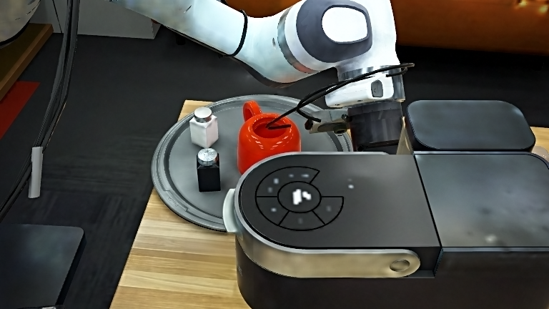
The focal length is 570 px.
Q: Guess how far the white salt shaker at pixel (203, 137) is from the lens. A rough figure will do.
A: 98 centimeters.
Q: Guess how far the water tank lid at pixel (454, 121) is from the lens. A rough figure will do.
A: 57 centimeters.
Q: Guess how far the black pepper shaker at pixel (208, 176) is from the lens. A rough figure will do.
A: 89 centimeters.
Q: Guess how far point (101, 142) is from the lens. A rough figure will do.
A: 212 centimeters.
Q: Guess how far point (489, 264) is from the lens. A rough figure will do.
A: 46 centimeters.
